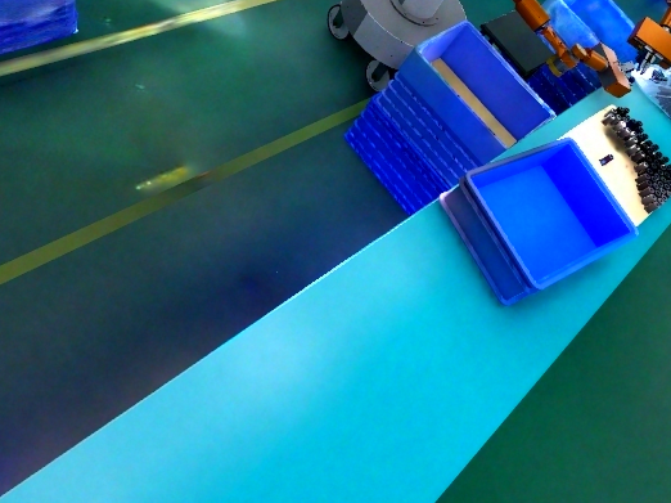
- width (the blue tub located at (568, 220)) (meters): 0.28
- the blue crate located at (473, 142) vs the blue tub located at (568, 220) closest: blue tub
- camera depth of the crate located at (417, 188) (meters): 2.19
